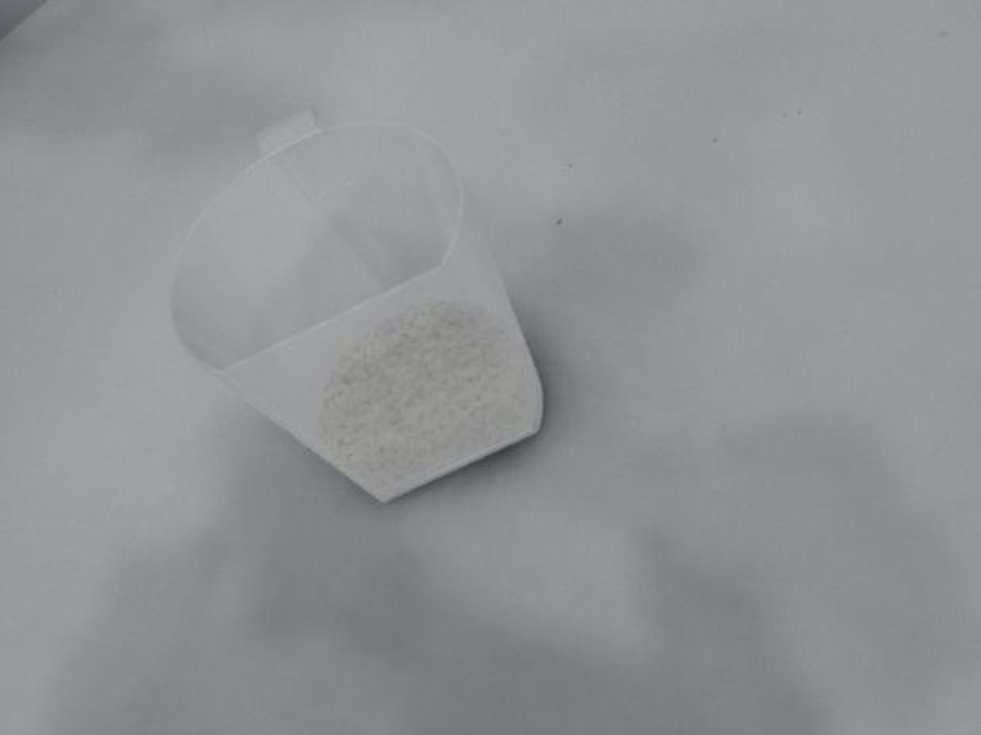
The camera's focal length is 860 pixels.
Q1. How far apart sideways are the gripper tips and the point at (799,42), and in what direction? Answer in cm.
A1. Right by 11.5 cm

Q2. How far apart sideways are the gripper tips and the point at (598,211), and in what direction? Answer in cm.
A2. Right by 4.7 cm

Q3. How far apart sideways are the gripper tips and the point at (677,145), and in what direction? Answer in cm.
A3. Right by 7.2 cm

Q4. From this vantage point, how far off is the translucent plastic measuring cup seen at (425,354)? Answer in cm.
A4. Approx. 18.7 cm

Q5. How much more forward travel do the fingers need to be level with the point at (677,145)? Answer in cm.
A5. Approx. 21.2 cm

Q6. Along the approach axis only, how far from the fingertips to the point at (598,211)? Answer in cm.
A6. Approx. 20.4 cm

